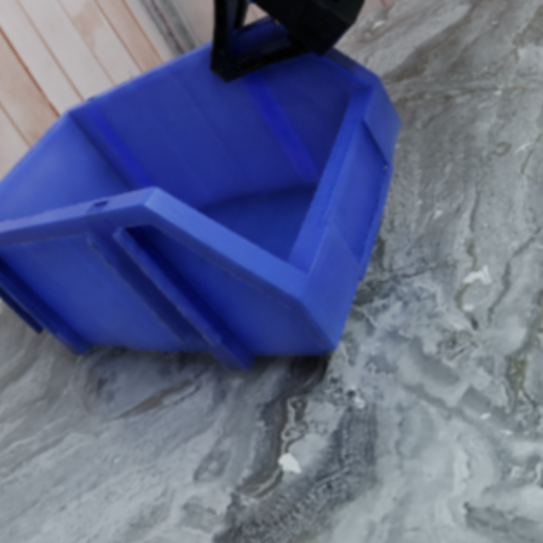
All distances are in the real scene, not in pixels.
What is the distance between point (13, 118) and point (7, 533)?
1.614 ft

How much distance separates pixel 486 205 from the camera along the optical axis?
11.17 inches

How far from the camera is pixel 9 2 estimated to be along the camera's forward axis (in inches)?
22.75

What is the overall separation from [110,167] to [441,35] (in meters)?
0.340

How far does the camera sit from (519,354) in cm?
20.8

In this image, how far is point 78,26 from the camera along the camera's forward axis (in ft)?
2.216

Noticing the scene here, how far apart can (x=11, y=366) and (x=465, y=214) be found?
325 millimetres

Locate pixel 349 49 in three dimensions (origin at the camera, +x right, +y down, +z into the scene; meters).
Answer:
(0.094, -0.247, 0.587)

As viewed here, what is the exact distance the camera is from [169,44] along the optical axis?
32.13 inches

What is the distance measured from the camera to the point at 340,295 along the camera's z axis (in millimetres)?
225

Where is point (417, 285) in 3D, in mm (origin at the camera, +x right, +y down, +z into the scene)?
(71, 9, 268)

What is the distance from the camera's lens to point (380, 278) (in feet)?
0.934

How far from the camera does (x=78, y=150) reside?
38.6cm
